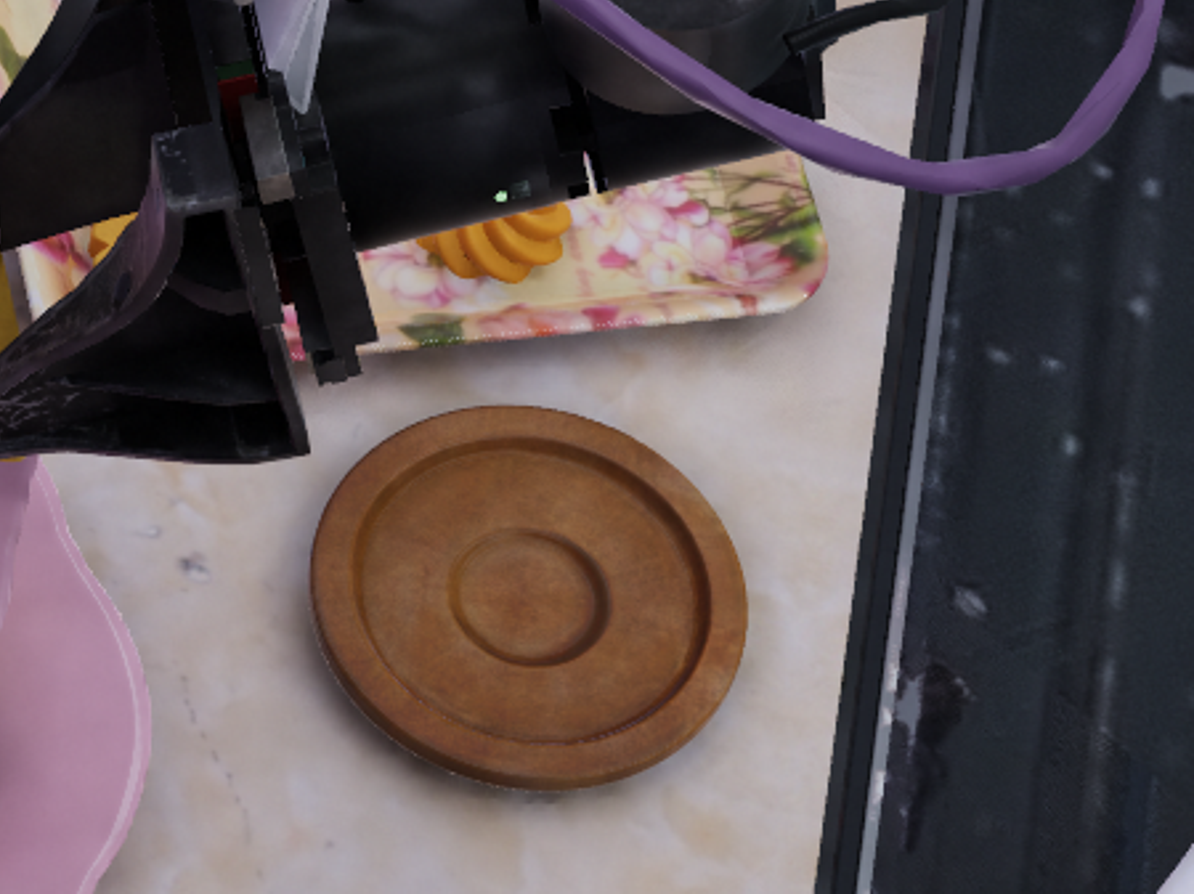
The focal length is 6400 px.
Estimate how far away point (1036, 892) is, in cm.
158.9
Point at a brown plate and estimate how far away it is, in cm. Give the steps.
Pixel: (561, 638)
Opposite edges: (307, 598), (747, 598)
Span in the image = 747 - 307 = 440 px
Physical span ≈ 11.2 cm
Depth = focal length × physical span / span in the image = 6400 × 11.2 / 440 = 162.9 cm
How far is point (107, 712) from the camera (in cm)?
155.1
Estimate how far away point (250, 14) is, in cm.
136.9
